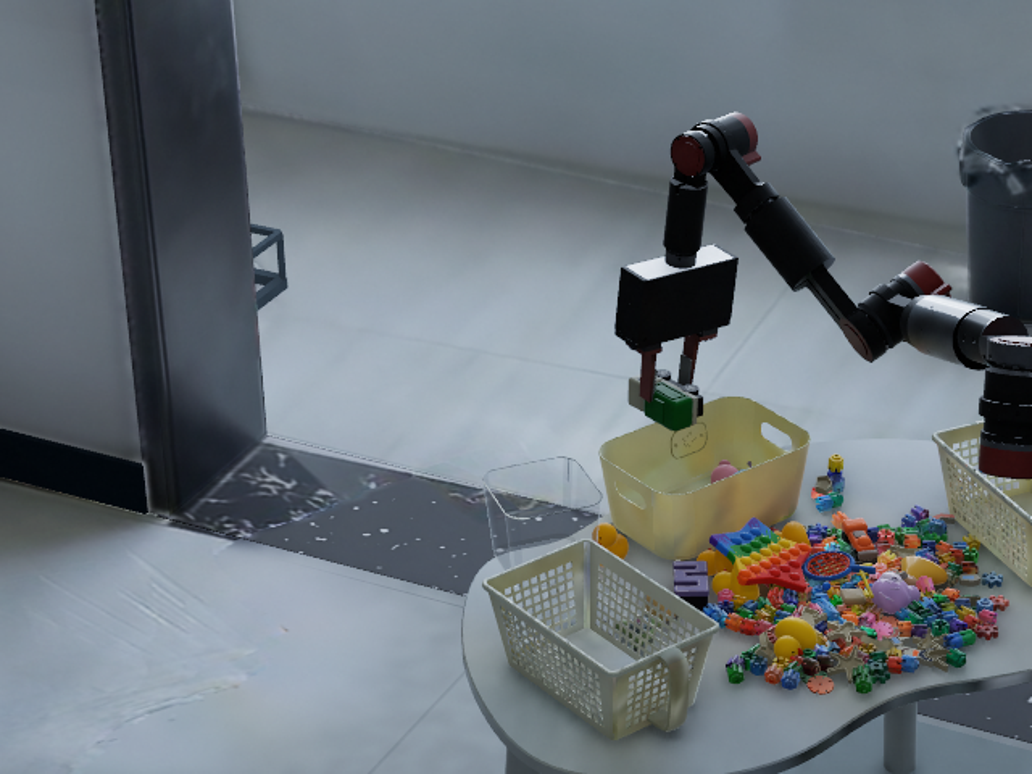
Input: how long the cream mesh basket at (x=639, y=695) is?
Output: 0.26 m
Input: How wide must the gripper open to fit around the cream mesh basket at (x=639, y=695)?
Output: 0.17 m
